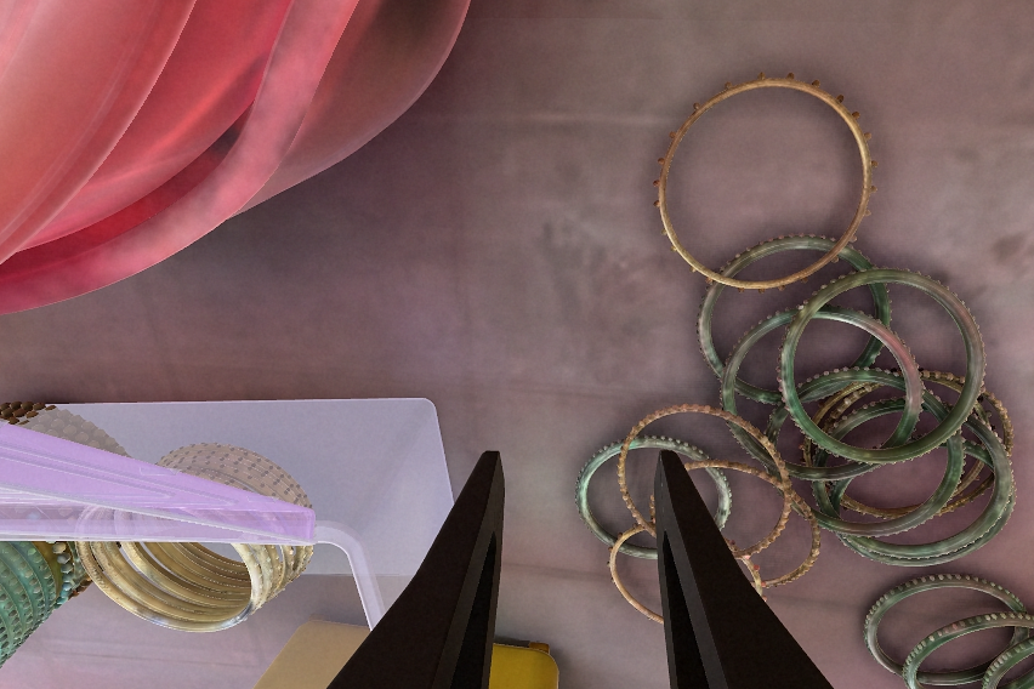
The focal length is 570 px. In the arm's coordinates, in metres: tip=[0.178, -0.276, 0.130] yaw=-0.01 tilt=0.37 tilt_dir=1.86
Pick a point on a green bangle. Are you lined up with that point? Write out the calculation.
Green bangle: at (16, 561)
Spot straight below the gripper: (603, 333)
Gap right in the picture ~ -0.180 m
Gap up in the picture ~ -0.065 m
Picture right, in the arm's axes = (cos(yaw), sin(yaw)) = (cos(-0.01), sin(-0.01)) = (1.000, -0.010)
Picture up, in the arm's axes = (-sin(yaw), cos(yaw)) = (0.010, 1.000)
Move = gap right * picture right + gap up * picture up = -0.180 * (1.000, -0.010) + (-0.065) * (0.010, 1.000) = (-0.181, -0.063) m
Target = tip + move = (0.178, -0.276) + (-0.181, -0.063) = (-0.003, -0.339) m
Distance to move = sqrt((-0.181)**2 + (-0.063)**2) = 0.192 m
Lined up (within 0.02 m)? 0.192 >= 0.02, so no
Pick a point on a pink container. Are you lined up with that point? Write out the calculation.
Pink container: at (402, 24)
Spot straight below the gripper: (603, 333)
Gap right in the picture ~ -0.024 m
Gap up in the picture ~ 0.082 m
Picture right, in the arm's axes = (cos(yaw), sin(yaw)) = (cos(-0.01), sin(-0.01)) = (1.000, -0.010)
Picture up, in the arm's axes = (-sin(yaw), cos(yaw)) = (0.010, 1.000)
Move = gap right * picture right + gap up * picture up = -0.024 * (1.000, -0.010) + 0.082 * (0.010, 1.000) = (-0.023, 0.082) m
Target = tip + move = (0.178, -0.276) + (-0.023, 0.082) = (0.155, -0.194) m
Distance to move = sqrt((-0.023)**2 + 0.082**2) = 0.085 m
Lined up (within 0.02 m)? 0.085 >= 0.02, so no
